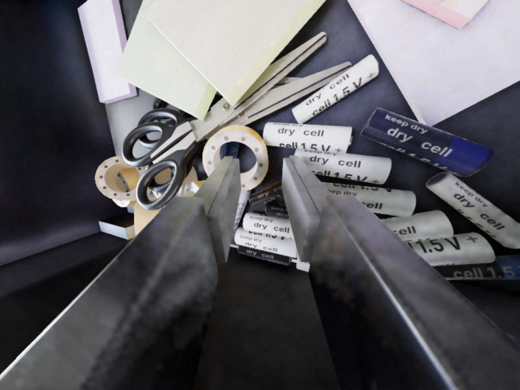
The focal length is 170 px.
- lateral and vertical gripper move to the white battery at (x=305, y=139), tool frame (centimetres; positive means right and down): (2.5, -1.4)
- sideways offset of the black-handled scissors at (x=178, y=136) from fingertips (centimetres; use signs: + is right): -5.6
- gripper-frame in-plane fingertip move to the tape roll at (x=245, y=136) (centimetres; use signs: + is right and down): (-0.9, -1.5)
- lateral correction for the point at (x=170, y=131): left
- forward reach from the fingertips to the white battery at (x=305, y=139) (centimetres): 1.6
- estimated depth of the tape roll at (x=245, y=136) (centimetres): 9.5
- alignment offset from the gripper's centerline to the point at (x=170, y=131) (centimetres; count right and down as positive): (-6.3, -1.4)
